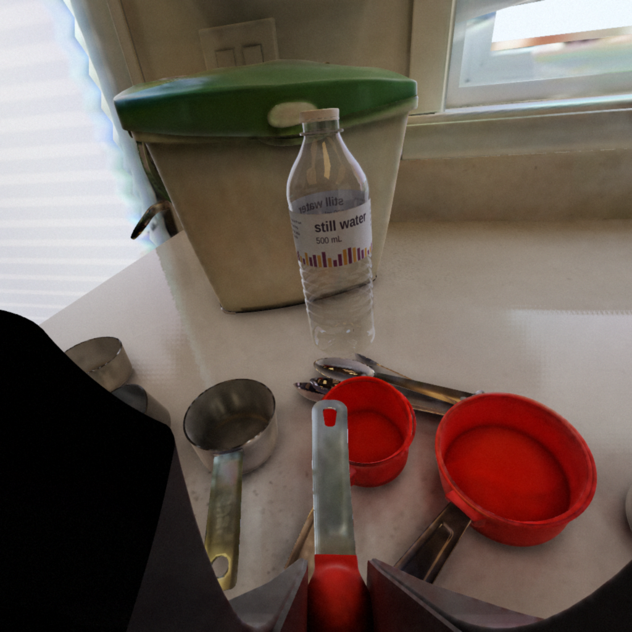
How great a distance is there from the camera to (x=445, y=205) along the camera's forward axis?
58.5 cm

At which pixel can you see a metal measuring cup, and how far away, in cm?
(214, 427), 25.6 cm

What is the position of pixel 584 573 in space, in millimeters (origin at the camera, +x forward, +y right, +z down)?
(166, 132, 127)

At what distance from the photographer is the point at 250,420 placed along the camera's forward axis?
26.1 centimetres

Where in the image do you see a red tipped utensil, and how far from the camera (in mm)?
(348, 609), 86 mm

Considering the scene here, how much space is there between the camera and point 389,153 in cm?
33.2

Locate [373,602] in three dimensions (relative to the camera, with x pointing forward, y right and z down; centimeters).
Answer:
(8.9, 1.5, 7.6)

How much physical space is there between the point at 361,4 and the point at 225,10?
0.679 ft

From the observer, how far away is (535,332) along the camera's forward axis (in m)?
0.323

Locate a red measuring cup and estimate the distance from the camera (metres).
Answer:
(523, 468), 0.200 metres

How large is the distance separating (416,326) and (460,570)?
0.704ft

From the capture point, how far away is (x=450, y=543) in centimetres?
15.8

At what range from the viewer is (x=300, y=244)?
260mm

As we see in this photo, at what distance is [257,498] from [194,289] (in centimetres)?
31.8

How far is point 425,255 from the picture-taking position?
48.7 cm

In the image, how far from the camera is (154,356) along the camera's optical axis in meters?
0.341

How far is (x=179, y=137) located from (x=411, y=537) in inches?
12.66

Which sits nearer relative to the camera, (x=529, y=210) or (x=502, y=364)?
(x=502, y=364)

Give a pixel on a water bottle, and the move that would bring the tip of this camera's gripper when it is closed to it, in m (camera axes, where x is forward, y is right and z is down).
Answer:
(331, 270), offset (0.160, 0.007, -0.111)

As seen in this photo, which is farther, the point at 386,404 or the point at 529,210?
the point at 529,210
